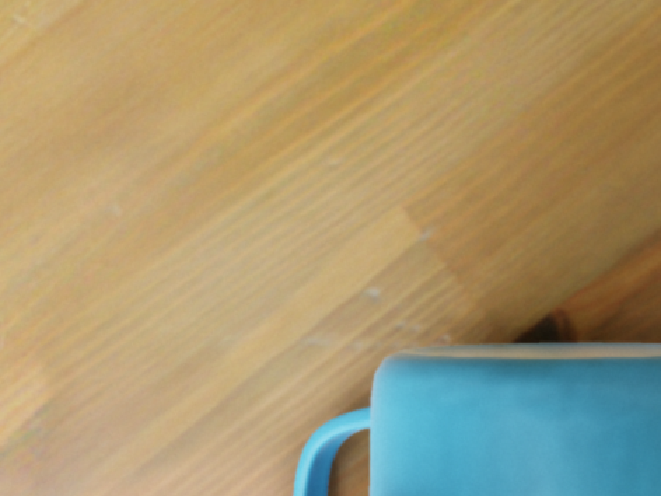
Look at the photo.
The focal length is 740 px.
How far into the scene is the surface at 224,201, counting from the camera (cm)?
roughly 20.1 centimeters

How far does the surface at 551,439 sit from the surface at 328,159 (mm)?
roughly 106 millimeters

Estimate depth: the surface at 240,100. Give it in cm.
roughly 20.1 centimeters

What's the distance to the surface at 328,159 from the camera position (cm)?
roughly 19.8 centimeters

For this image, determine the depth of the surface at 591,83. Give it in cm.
roughly 19.1 centimeters

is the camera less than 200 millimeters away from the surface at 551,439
yes

